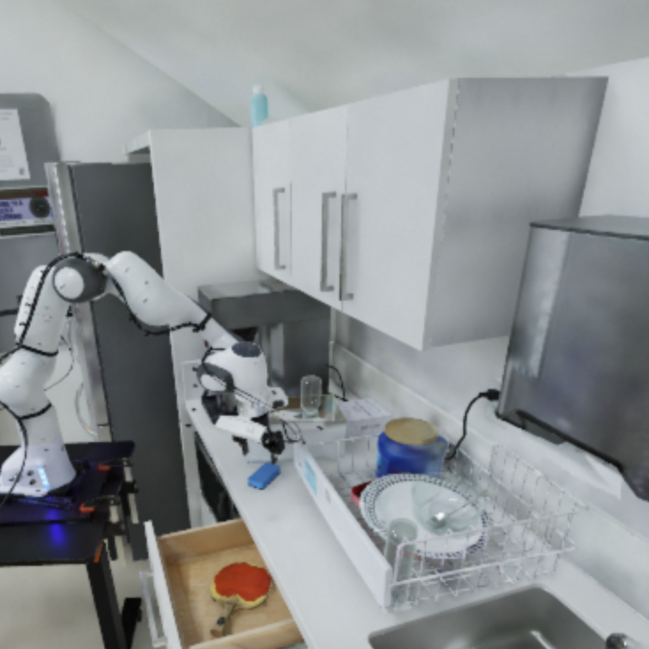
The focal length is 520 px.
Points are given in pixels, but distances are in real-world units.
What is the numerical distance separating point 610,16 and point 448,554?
3.116 ft

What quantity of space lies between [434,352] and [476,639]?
0.775 metres

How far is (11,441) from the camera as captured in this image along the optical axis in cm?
259.3

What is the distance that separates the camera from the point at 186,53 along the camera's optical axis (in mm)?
2172

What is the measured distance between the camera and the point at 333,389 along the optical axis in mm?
2076

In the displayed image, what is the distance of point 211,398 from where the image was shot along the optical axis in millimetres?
1932

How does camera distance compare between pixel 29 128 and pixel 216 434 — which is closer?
pixel 216 434

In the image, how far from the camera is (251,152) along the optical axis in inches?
73.16

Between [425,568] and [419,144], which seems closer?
[419,144]

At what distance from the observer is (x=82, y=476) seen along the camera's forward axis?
4.745 ft

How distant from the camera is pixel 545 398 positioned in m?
0.947

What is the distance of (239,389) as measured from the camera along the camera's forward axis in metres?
1.197

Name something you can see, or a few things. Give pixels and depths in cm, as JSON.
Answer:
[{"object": "open drawer", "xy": [183, 621], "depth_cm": 109.9}, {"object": "cabinet door", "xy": [382, 264], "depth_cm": 117.6}, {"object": "white dish rack", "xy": [375, 572], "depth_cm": 95.7}]

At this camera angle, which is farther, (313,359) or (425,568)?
(313,359)

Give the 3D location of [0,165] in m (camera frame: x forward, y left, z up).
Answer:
(2.321, 1.479, 0.708)

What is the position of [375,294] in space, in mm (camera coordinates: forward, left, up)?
(1213, -102, 53)

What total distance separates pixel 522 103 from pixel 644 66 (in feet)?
0.627

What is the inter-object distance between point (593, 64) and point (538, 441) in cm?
67.6
